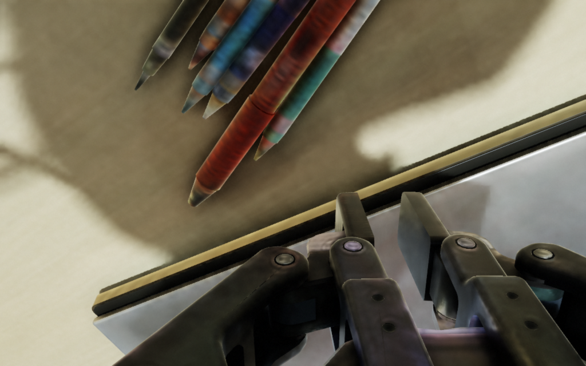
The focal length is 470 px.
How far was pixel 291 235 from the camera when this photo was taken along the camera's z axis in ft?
0.743

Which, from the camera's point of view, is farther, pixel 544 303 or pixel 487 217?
pixel 487 217

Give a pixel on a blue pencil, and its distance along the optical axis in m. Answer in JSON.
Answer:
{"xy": [261, 10], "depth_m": 0.177}

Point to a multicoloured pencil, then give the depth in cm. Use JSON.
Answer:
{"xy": [224, 20], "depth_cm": 17.9}

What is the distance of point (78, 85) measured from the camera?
19.8 centimetres

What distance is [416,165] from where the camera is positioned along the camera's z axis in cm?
22.6

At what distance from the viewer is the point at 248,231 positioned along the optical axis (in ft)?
0.798

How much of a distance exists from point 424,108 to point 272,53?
7.2 centimetres

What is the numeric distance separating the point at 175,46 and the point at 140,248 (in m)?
0.112

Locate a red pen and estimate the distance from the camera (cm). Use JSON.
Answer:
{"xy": [279, 88], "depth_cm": 18.9}

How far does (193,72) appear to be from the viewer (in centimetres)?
19.7

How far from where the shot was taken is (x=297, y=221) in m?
0.227

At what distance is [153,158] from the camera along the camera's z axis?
0.715 ft

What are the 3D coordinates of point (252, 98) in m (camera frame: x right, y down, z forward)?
(-0.017, -0.035, 0.195)

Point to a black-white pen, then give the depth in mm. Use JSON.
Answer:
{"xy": [183, 19], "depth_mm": 178}

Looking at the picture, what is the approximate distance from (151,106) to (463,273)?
14.7 cm

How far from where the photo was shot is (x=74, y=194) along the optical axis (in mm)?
227

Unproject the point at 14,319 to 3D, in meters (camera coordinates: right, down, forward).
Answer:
(-0.160, 0.079, 0.271)

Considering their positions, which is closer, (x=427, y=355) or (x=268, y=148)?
(x=427, y=355)

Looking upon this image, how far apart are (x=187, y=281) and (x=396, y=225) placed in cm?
10.8

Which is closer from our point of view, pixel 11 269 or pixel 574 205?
pixel 574 205
